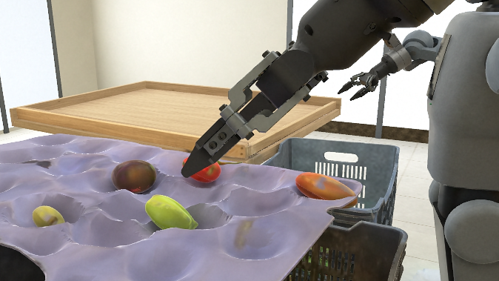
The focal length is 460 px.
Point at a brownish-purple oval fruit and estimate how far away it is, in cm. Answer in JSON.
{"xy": [126, 174], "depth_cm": 49.7}
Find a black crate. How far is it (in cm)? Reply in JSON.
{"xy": [382, 254], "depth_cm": 99.8}
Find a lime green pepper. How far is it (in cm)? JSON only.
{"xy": [177, 216], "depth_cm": 40.3}
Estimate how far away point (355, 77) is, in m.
1.577
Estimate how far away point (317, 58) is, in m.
0.302
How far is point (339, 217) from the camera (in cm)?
109.9
